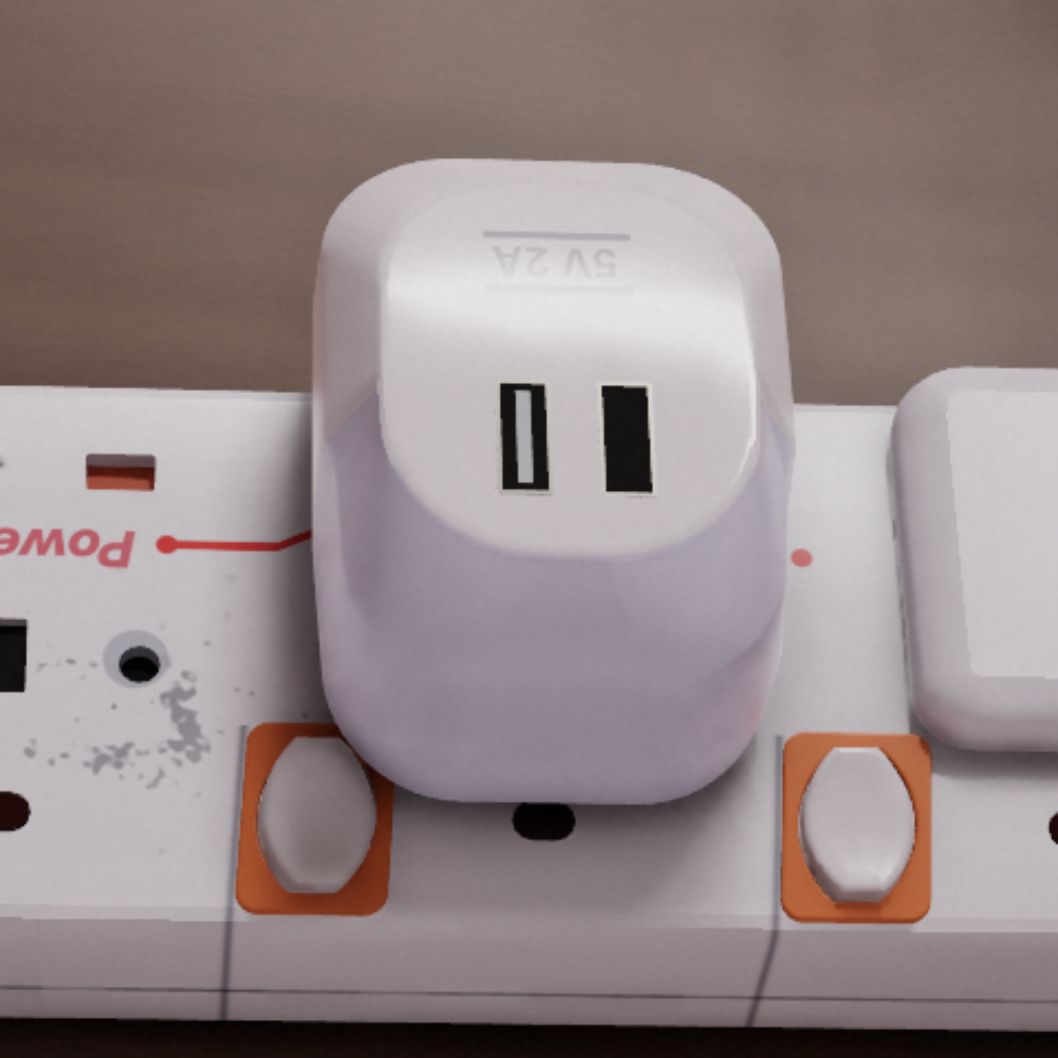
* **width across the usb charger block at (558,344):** 1.8in.
